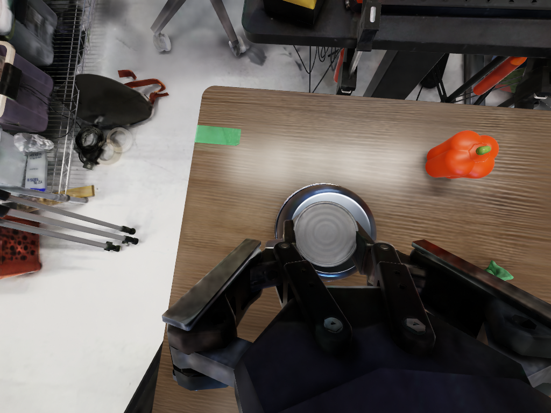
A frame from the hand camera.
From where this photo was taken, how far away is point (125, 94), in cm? Maybe 95.7 cm.
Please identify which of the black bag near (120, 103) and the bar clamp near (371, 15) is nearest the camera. The bar clamp is closest.
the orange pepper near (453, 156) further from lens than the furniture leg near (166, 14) No.
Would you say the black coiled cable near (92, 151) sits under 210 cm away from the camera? Yes.
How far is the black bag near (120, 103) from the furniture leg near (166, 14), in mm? That's roughly 436 mm.
